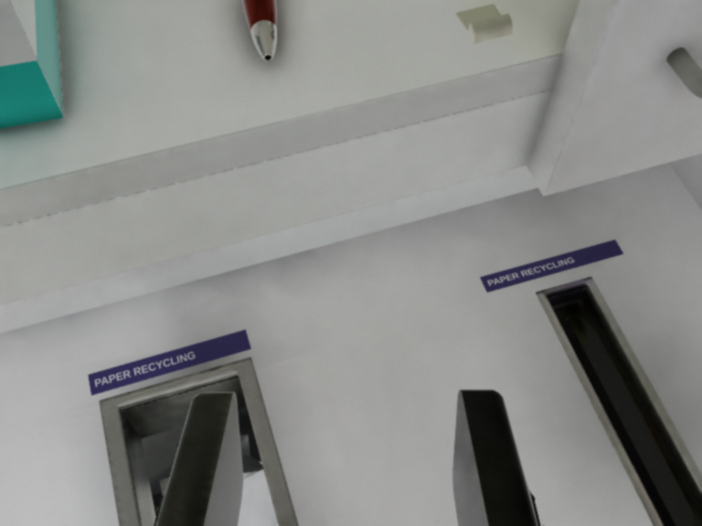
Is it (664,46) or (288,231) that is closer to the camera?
(664,46)

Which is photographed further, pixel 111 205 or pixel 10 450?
pixel 10 450

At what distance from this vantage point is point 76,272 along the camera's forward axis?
0.317m

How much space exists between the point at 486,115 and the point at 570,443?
0.550m

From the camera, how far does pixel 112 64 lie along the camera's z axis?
0.296 meters

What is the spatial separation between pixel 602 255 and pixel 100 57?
0.720 meters

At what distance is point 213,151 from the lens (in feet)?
0.924

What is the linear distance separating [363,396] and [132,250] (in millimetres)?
520

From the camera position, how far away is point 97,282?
0.820 m

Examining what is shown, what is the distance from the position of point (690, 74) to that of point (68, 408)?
0.701 meters

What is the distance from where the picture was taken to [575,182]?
35.0 centimetres

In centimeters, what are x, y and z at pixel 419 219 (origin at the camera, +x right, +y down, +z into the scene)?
(8.3, -5.3, 92.2)

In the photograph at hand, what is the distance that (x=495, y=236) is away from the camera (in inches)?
35.85

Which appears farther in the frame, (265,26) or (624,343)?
(624,343)

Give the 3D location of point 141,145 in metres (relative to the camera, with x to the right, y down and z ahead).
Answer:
(-0.076, -0.042, 0.275)

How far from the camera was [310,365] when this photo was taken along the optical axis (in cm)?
82.3

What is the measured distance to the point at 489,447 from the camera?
0.106 meters
